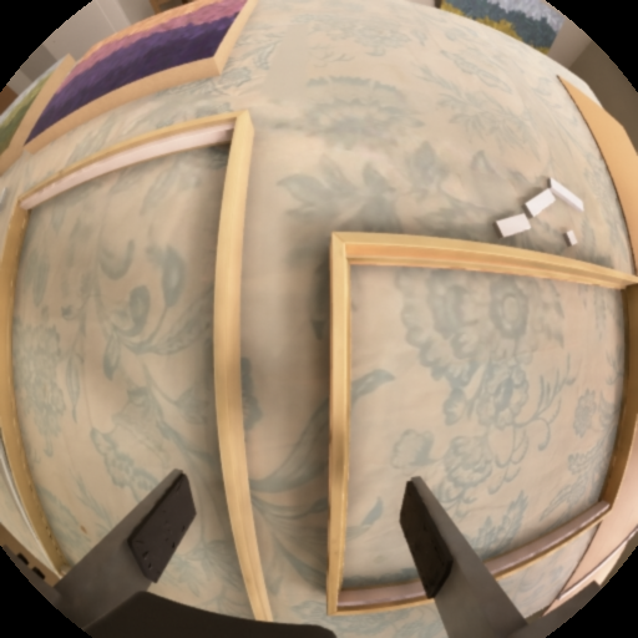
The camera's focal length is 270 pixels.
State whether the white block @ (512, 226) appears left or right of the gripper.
right
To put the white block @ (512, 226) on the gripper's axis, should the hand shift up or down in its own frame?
up
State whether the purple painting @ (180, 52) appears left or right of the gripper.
left
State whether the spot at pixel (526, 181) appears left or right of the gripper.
right
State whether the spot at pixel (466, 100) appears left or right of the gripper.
right
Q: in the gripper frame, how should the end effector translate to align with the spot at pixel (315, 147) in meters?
right 0.008 and up 0.174
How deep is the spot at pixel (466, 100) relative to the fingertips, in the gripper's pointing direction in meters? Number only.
0.064
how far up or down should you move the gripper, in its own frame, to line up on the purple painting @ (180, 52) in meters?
up 0.302
